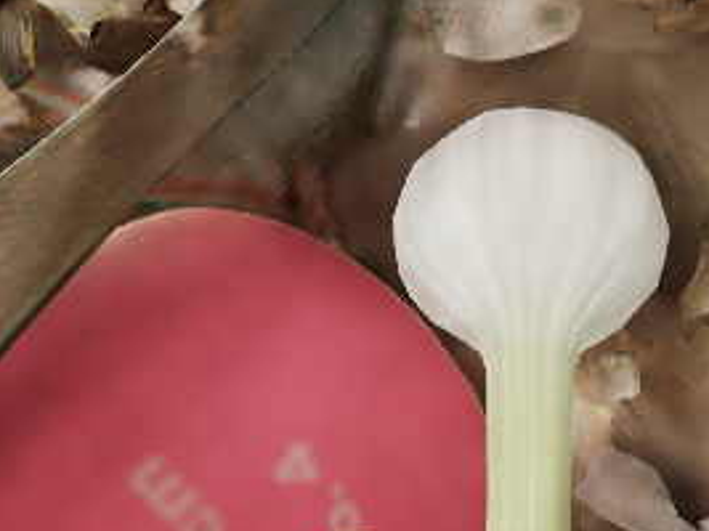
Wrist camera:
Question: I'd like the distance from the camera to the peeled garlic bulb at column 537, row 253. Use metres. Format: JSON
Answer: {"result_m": 0.211}

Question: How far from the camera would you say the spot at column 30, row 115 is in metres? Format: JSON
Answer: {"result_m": 0.379}

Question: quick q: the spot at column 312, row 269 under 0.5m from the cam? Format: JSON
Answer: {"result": true}

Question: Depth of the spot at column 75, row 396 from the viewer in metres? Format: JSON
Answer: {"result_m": 0.251}

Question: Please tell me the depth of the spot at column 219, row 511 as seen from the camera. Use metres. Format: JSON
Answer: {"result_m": 0.244}

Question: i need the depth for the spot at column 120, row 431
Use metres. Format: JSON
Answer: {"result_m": 0.247}

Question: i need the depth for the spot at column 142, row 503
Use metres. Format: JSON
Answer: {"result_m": 0.237}

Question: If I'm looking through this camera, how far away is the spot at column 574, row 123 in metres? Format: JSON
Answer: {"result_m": 0.222}

